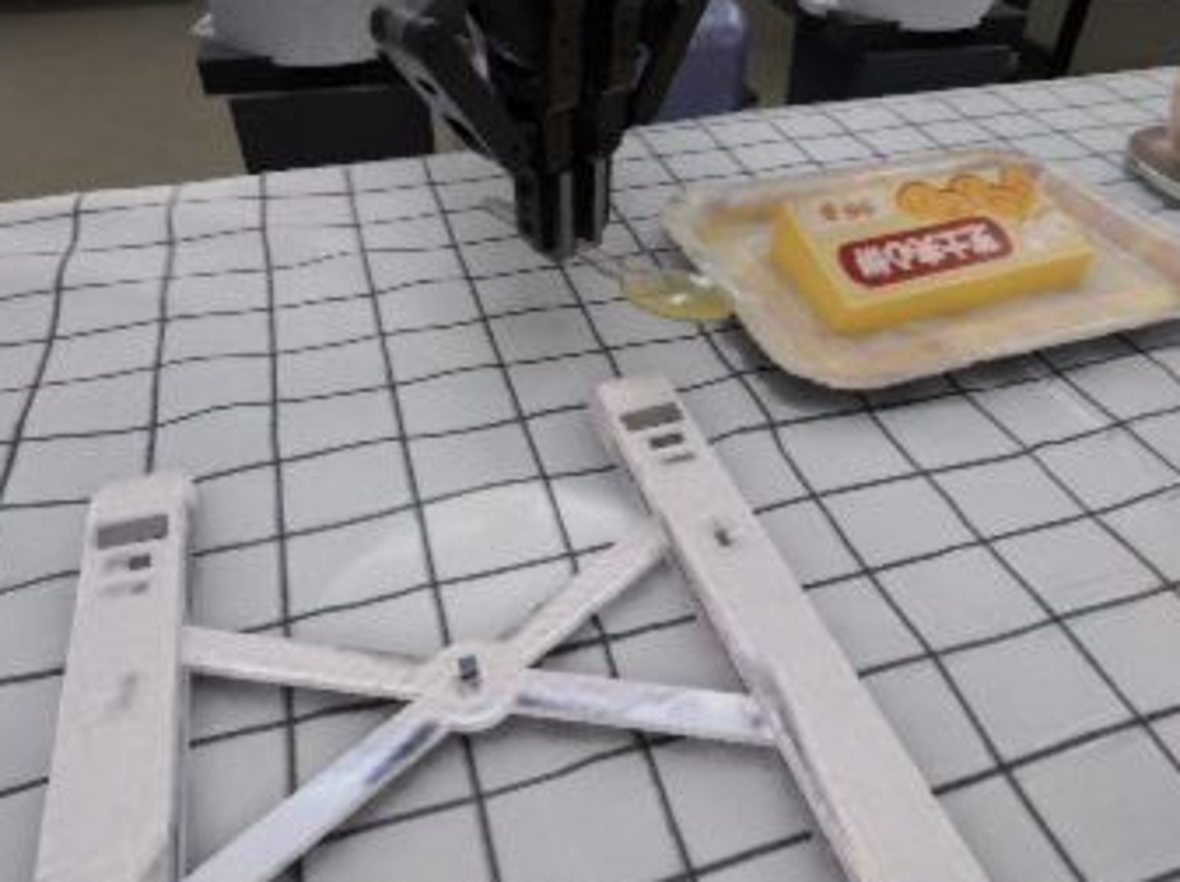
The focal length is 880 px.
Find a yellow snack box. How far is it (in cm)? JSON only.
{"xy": [971, 229], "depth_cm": 43.9}
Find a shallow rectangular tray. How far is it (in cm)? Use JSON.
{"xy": [1153, 250], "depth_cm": 46.1}
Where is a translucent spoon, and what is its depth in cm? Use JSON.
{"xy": [695, 306], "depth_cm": 30.7}
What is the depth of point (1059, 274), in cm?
43.7
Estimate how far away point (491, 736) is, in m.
0.252
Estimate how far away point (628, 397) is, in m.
0.340
